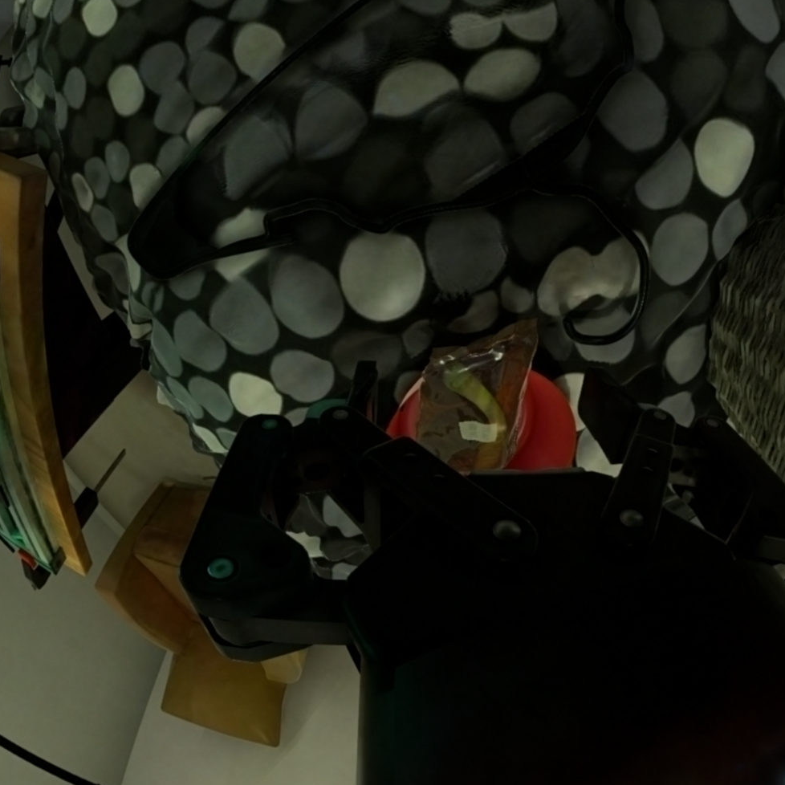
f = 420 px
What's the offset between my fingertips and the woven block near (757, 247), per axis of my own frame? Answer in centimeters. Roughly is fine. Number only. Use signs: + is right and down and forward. [19, -6, 5]
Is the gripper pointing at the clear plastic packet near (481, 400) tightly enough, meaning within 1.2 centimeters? no
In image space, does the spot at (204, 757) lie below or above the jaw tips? below
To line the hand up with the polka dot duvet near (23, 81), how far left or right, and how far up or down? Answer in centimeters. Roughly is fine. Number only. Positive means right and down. [-32, -19]
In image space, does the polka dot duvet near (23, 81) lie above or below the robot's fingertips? above
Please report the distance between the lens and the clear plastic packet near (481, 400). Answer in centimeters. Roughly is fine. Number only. 20
